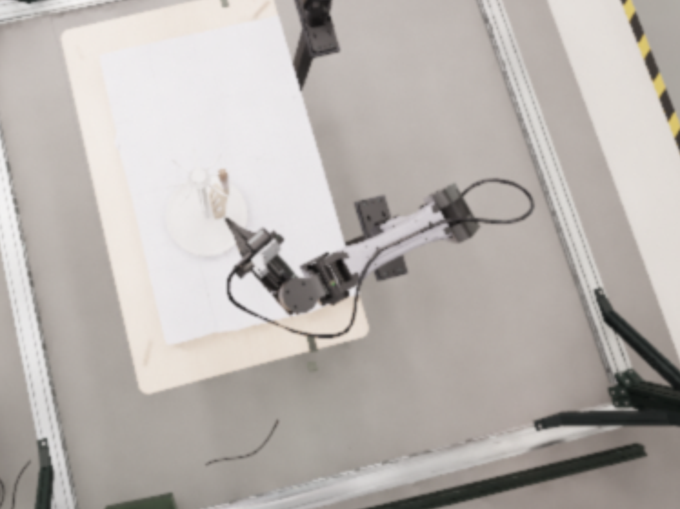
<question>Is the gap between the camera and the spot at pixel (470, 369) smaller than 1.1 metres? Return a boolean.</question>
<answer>false</answer>
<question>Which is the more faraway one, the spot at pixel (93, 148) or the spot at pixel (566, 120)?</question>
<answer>the spot at pixel (566, 120)</answer>
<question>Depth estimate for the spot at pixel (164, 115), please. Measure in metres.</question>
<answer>around 1.23 metres</answer>
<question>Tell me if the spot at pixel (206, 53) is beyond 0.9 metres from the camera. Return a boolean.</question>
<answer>true</answer>
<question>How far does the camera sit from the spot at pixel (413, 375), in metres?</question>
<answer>around 2.00 metres</answer>
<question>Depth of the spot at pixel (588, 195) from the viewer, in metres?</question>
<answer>around 2.21 metres</answer>
